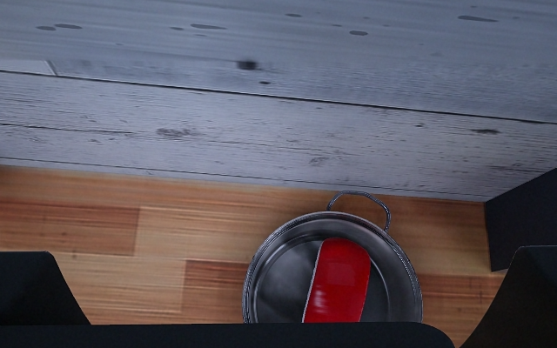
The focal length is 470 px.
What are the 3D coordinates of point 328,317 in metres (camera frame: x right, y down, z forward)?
(0.027, 0.078, 0.256)

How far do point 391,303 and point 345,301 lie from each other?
46 millimetres

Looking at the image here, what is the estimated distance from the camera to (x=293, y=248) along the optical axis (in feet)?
0.96

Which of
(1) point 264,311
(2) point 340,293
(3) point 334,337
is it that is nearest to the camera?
(3) point 334,337

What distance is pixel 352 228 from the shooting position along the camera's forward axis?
282mm

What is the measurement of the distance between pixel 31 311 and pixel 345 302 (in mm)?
224

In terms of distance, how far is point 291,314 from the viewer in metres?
0.28

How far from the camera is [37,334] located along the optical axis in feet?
0.13

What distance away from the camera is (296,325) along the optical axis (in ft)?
0.13

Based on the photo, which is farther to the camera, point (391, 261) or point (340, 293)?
point (391, 261)

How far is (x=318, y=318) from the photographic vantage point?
0.26 m

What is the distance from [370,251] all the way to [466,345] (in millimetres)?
234

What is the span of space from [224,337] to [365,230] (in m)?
0.25

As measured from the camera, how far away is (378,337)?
3.8cm

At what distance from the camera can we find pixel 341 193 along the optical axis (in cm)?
27.9

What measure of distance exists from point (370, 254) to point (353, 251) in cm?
2.8

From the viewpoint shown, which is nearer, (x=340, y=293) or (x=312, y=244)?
(x=340, y=293)

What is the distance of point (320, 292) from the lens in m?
0.26

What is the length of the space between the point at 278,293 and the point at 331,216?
57 millimetres

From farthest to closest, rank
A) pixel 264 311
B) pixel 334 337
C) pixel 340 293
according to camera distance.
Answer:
pixel 264 311
pixel 340 293
pixel 334 337

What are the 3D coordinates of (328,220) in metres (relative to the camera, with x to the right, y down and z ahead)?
(0.029, 0.027, 0.277)

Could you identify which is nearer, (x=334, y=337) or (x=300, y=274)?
(x=334, y=337)

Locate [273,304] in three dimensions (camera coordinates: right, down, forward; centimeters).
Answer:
(-0.3, 7.7, 28.1)
